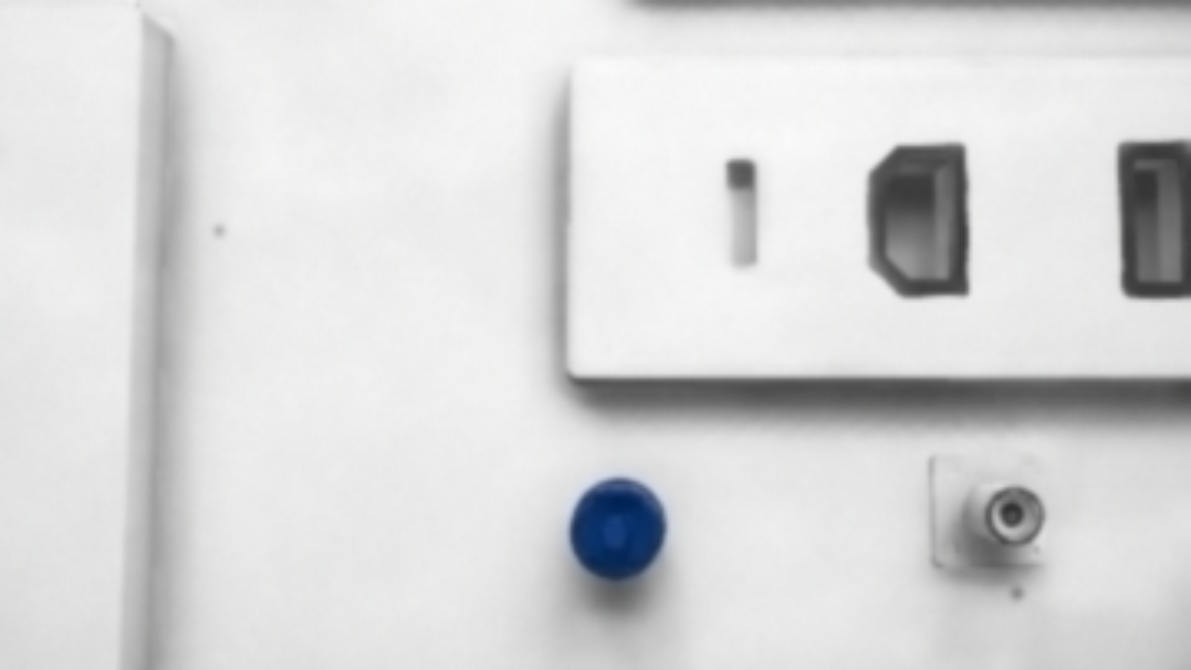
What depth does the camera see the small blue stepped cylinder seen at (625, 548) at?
I'd estimate 20 cm.

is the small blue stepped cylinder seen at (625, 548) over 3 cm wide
No

